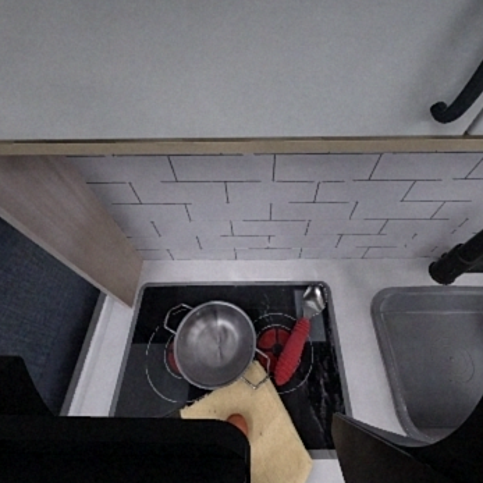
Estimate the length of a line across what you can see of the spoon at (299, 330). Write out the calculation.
True size: about 13.6 cm
Endpoints: (275, 382), (321, 285)
Apparent size = sqrt((321 - 275)^2 + (382 - 285)^2) = 107 px
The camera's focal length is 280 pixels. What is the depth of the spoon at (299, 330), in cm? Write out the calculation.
Distance from the camera = focal length * true size / apparent size = 280 * 13.6 / 107 = 35.6 cm
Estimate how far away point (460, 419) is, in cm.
36.5
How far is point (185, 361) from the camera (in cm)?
33.5
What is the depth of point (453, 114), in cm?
13.0
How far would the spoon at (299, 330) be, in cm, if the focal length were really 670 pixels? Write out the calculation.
Distance from the camera = focal length * true size / apparent size = 670 * 13.6 / 107 = 85.2 cm
